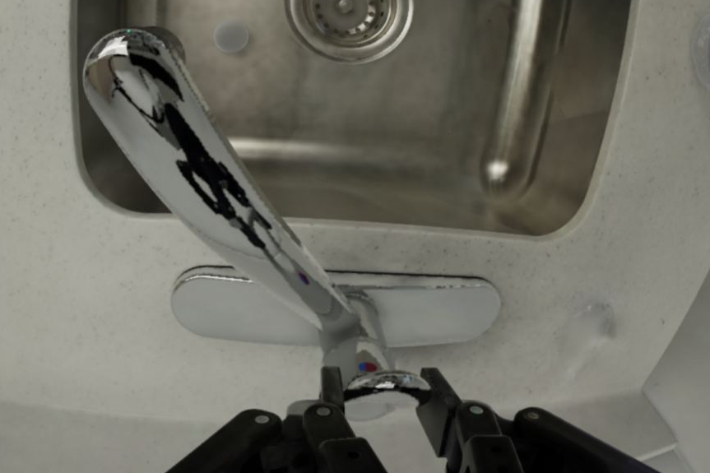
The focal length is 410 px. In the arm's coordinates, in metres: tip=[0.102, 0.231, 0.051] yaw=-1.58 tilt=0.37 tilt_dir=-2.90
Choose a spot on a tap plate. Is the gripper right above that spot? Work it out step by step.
Tap plate: pixel (425, 318)
Spot straight below the gripper: (336, 241)
Error right in the image ~ 0.069 m
Error up in the image ~ -0.054 m
Image right, in the arm's axes = (cos(yaw), sin(yaw)) = (cos(-1.58), sin(-1.58)) = (-0.009, -1.000)
Image up, in the arm's axes = (-sin(yaw), cos(yaw)) = (1.000, -0.009)
Move = error right * image right + error up * image up = 0.069 * (-0.009, -1.000) + (-0.054) * (1.000, -0.009) = (-0.055, -0.069) m
Target = tip + move = (0.102, 0.231) + (-0.055, -0.069) = (0.047, 0.162) m
Distance to move = sqrt((-0.055)**2 + (-0.069)**2) = 0.088 m
Lined up (within 0.02 m)? 0.088 >= 0.02, so no
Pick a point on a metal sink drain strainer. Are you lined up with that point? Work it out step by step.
Metal sink drain strainer: pixel (351, 4)
Spot straight below the gripper: (336, 241)
Error right in the image ~ 0.025 m
Error up in the image ~ 0.169 m
Image right, in the arm's axes = (cos(yaw), sin(yaw)) = (cos(-1.58), sin(-1.58)) = (-0.009, -1.000)
Image up, in the arm's axes = (-sin(yaw), cos(yaw)) = (1.000, -0.009)
Move = error right * image right + error up * image up = 0.025 * (-0.009, -1.000) + 0.169 * (1.000, -0.009) = (0.169, -0.027) m
Target = tip + move = (0.102, 0.231) + (0.169, -0.027) = (0.271, 0.204) m
Distance to move = sqrt(0.169**2 + (-0.027)**2) = 0.171 m
Lined up (within 0.02 m)? 0.171 >= 0.02, so no
